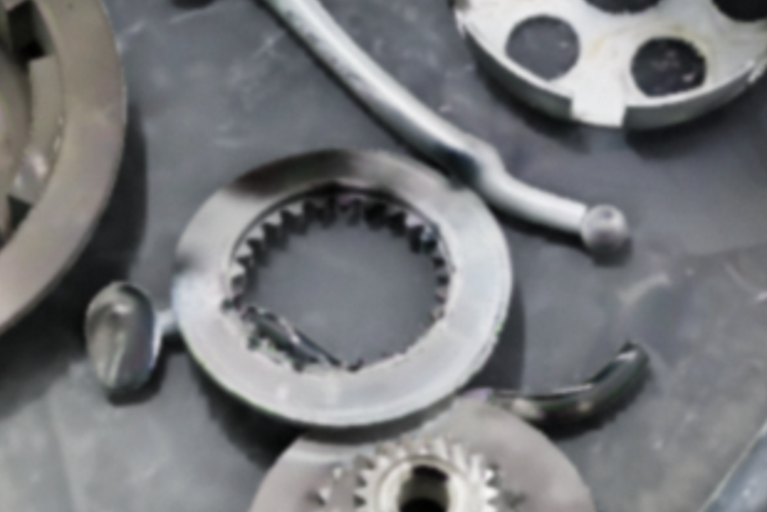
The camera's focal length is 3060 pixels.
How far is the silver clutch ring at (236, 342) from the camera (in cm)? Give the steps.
Physical span ≈ 9.5 cm
Edge pixels: (170, 289), (511, 289)
Apparent span = 511 − 170 = 341 px
Depth = focal length × physical span ÷ apparent span = 3060 × 9.5 ÷ 341 = 85.2 cm
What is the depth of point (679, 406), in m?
0.860
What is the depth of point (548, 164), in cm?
88.7
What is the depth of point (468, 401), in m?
0.840
